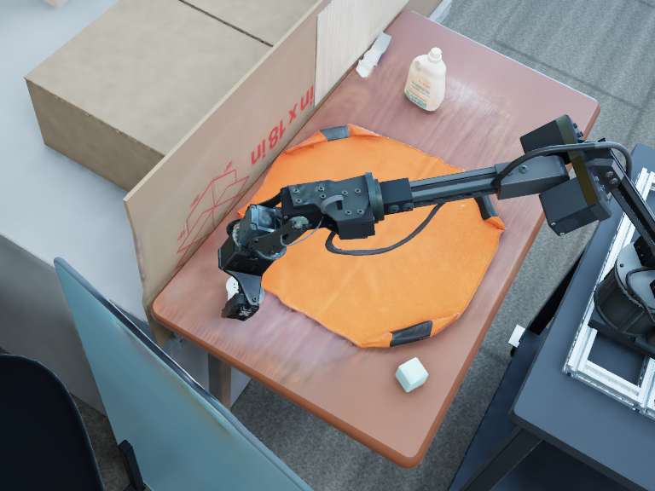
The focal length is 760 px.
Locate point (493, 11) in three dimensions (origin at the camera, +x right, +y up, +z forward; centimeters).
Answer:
(53.3, 75.2, 242.9)

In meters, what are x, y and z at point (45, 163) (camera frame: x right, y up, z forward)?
(-0.409, 0.120, 1.099)

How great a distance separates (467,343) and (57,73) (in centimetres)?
64.2

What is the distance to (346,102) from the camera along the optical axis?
1.08 metres

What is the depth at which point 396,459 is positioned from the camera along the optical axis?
804mm

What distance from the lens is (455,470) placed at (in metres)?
1.58

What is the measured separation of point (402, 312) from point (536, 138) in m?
0.27

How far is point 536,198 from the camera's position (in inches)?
40.14

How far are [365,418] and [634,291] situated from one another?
344 millimetres

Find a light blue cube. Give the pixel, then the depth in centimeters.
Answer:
(407, 377), 82.5 centimeters

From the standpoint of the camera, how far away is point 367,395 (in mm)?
835

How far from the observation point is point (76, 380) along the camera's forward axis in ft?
4.69

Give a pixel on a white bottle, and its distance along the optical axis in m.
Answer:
(427, 84), 1.048 m

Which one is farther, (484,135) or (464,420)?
(464,420)

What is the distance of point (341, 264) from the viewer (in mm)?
920

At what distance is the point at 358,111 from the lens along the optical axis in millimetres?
1071

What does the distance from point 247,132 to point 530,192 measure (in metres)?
0.36

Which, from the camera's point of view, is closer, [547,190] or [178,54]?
[547,190]

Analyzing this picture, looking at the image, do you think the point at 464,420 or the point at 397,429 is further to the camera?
the point at 464,420
